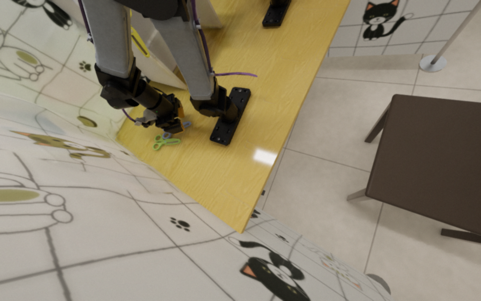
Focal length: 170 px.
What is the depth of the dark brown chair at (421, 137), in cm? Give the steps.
True size ≈ 41.6 cm
Opposite edges: (414, 213), (426, 96)
Size in the image = sqrt((426 - 414)^2 + (213 - 96)^2) = 118 px
Distance = focal length * true size / size in the image = 170 * 41.6 / 118 = 59.9 cm
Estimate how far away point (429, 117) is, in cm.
60.4
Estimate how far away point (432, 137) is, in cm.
58.4
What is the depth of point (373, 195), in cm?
59.7
